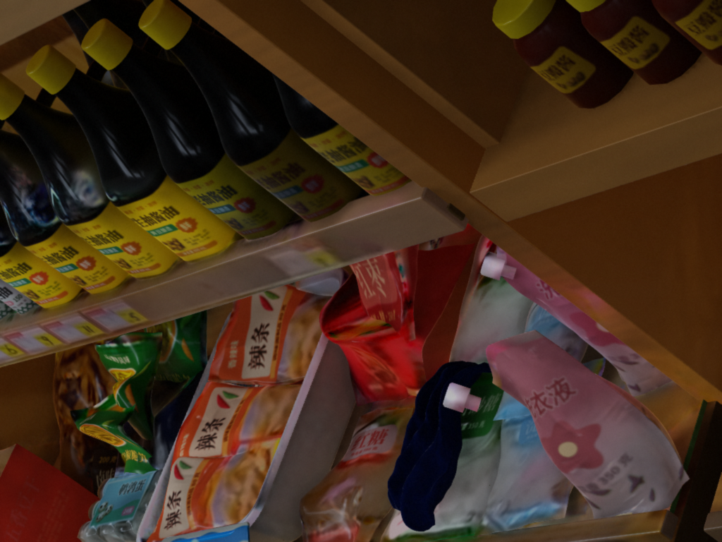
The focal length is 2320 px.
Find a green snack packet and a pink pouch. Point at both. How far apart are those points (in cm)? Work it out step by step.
Green snack packet: at (130, 359), depth: about 259.8 cm
Pink pouch: at (608, 447), depth: about 190.5 cm
Difference across the image: about 46.4 cm
Depth difference = 259.8 - 190.5 = 69.3 cm
Distance = sqrt(difference across the image^2 + depth difference^2) = sqrt(46.4^2 + 69.3^2) = 83.4 cm
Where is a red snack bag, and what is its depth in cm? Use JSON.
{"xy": [405, 372], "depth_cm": 229.5}
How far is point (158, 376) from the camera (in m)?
2.662
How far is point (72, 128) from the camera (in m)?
2.071
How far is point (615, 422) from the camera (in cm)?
189.1
